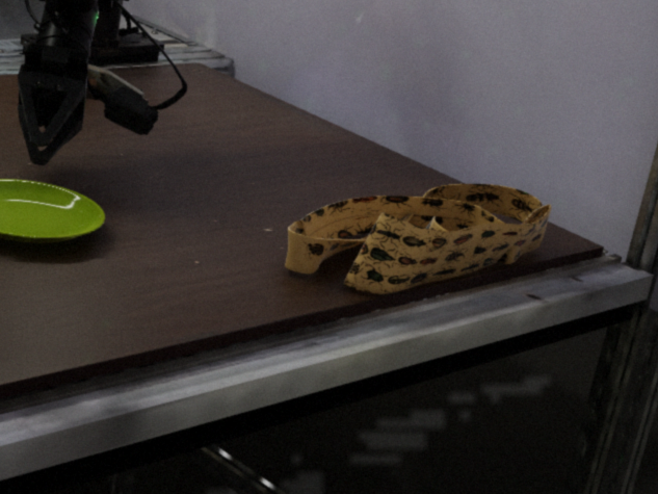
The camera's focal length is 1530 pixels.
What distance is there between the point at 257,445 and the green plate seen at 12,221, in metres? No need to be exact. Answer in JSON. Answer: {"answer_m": 1.4}
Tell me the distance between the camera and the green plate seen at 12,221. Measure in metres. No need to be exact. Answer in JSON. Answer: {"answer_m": 1.5}
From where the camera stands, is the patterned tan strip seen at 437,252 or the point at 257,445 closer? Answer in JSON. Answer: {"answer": "patterned tan strip seen at 437,252"}
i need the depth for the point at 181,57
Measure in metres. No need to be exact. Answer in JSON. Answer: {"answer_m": 2.2}
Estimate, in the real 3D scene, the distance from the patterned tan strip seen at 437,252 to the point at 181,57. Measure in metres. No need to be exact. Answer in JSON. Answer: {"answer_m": 0.8}
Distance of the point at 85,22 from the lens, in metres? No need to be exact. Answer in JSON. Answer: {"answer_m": 1.6}
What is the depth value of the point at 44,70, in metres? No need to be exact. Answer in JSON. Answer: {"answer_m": 1.6}
